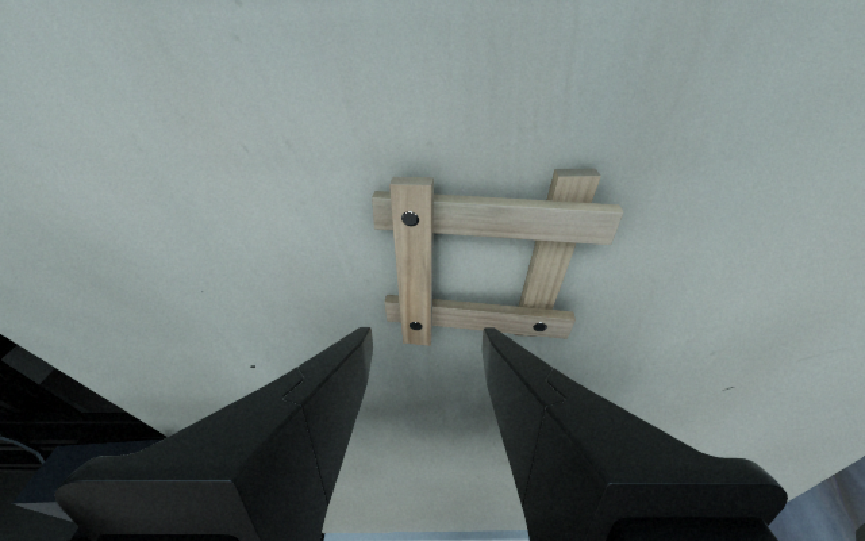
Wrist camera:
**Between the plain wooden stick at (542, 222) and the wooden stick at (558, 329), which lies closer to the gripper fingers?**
the plain wooden stick

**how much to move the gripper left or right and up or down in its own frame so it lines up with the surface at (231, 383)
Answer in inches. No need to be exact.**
left by 6in and down by 5in

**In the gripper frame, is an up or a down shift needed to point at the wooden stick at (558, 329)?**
down

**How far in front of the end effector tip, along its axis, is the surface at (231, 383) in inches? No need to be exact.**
4in

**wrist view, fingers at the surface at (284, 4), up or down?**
up

